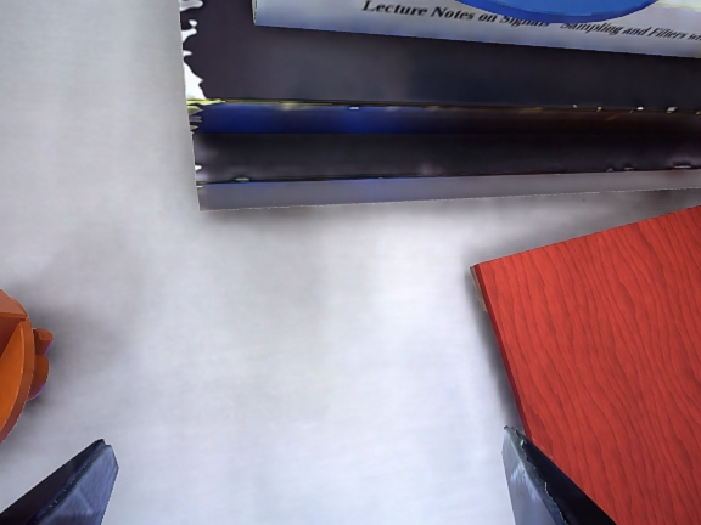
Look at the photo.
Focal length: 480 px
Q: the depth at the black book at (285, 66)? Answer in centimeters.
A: 12.9
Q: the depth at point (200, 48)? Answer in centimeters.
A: 12.3
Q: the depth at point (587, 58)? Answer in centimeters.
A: 15.8
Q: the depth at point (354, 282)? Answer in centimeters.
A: 17.4
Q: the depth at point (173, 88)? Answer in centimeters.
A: 17.1
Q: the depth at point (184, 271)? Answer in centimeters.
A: 16.0
